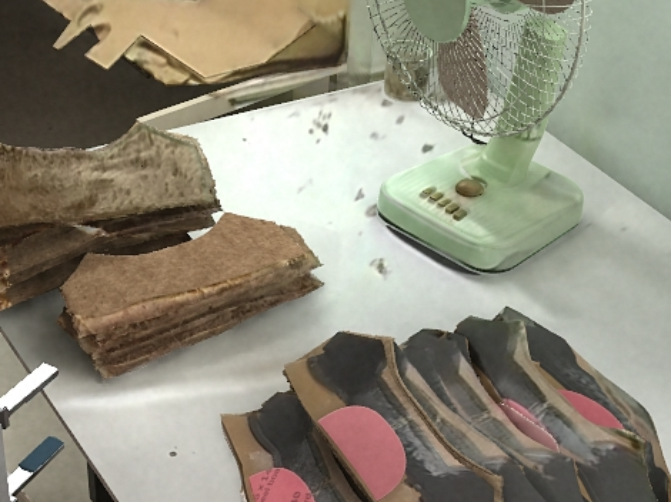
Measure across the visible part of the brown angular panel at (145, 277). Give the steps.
Real size ≈ 31.9 cm
Edges: (65, 302), (286, 234)
Size in the image = √((286 − 65)² + (302 − 234)²) = 231 px
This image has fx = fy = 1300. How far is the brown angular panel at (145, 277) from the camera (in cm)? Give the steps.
Depth = focal length × real size ÷ size in the image = 1300 × 31.9 ÷ 231 = 179.5 cm
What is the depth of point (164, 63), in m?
2.27
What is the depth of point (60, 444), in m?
1.41
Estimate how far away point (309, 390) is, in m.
1.54
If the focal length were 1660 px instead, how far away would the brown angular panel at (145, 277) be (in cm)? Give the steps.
Depth = focal length × real size ÷ size in the image = 1660 × 31.9 ÷ 231 = 229.2 cm
